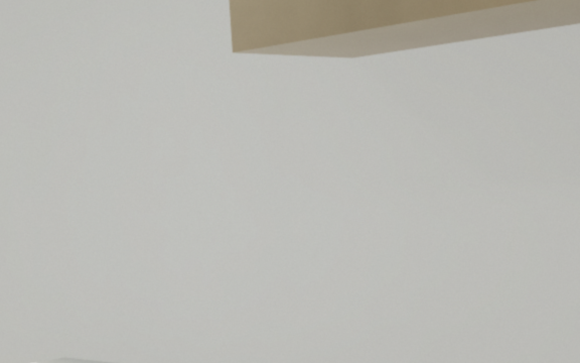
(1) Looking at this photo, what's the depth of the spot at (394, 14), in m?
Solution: 1.73 m
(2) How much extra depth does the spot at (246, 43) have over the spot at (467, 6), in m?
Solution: 0.31 m
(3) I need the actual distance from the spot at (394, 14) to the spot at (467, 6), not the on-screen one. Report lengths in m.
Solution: 0.13 m
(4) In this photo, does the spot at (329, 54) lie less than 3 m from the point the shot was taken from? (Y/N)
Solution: Y
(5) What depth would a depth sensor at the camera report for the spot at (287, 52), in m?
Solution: 2.03 m
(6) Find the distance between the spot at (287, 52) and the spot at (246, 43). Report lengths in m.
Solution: 0.11 m
